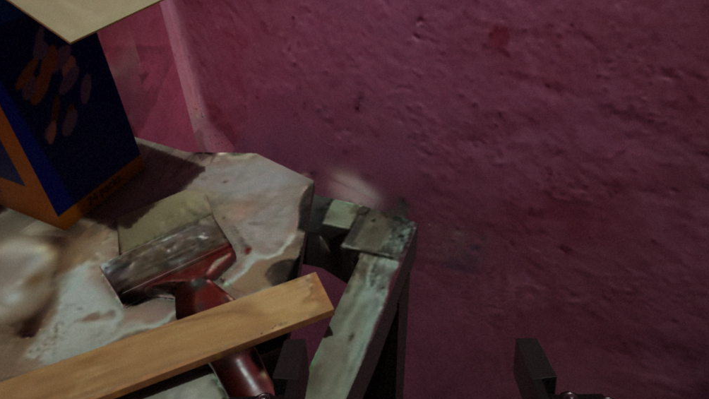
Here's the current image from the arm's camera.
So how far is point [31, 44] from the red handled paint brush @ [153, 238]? Best guess: 0.165 meters.
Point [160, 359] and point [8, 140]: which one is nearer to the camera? Point [160, 359] is in front.
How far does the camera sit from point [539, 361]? That's 0.163 meters.
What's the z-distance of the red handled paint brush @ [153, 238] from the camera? Somewhere near 0.421 meters.
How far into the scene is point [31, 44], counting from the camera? The camera is 0.382 meters from point [31, 44].
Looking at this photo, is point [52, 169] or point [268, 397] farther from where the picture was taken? Probably point [52, 169].
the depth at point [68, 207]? Its depth is about 0.445 meters.
